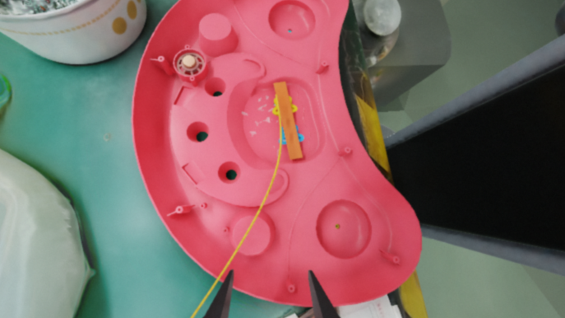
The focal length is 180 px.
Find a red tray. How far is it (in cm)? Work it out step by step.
Location: (373, 236)
Edge pixels: (141, 177), (355, 129)
Apparent size = sqrt((355 - 141)^2 + (177 - 129)^2) = 219 px
True size ≈ 19.5 cm
Depth = focal length * true size / apparent size = 180 * 19.5 / 219 = 16.0 cm
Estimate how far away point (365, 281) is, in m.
0.160
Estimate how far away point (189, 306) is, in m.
0.164
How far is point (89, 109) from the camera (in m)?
0.183
